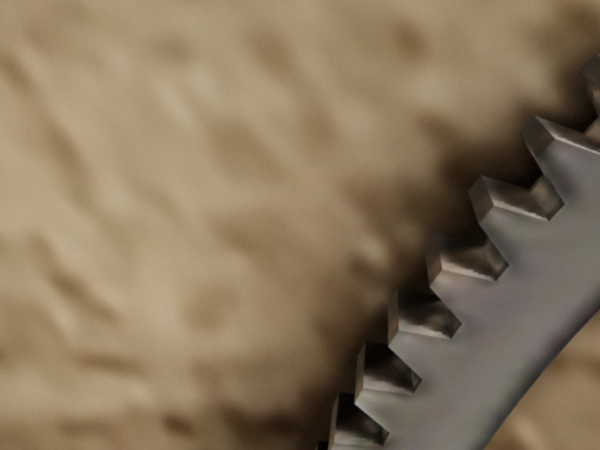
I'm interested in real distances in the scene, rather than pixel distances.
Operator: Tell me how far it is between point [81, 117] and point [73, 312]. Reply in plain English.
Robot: Close to 2.5 centimeters.
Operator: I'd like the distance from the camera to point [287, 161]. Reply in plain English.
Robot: Roughly 7.9 centimeters from the viewpoint.
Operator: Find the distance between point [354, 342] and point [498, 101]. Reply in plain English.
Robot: About 3.4 centimeters.
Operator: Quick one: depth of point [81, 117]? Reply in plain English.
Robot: That's 7.9 centimeters.
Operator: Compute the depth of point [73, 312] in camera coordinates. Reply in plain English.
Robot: It's 8.7 centimeters away.
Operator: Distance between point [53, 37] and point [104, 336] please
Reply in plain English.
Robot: I get 3.7 centimeters.
